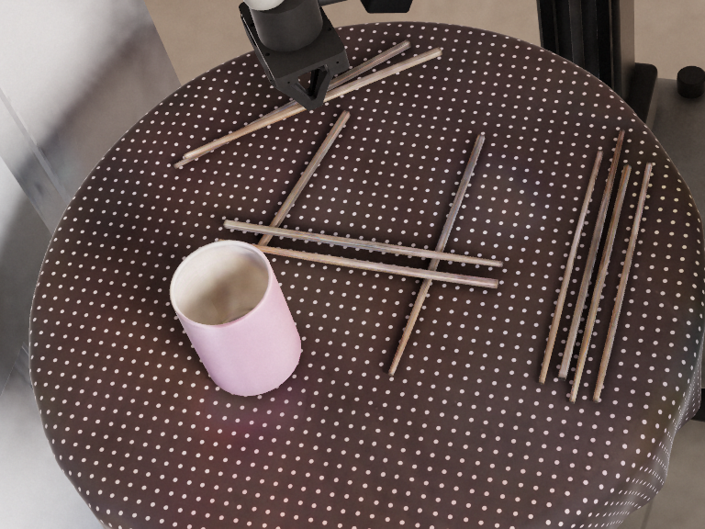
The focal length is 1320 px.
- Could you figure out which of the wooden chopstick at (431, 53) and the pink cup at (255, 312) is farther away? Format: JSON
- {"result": "wooden chopstick"}
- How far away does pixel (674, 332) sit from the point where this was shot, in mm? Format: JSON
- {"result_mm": 1058}
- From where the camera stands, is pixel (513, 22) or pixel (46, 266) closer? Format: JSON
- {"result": "pixel (46, 266)"}
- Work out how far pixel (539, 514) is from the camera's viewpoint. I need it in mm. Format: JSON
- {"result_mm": 992}
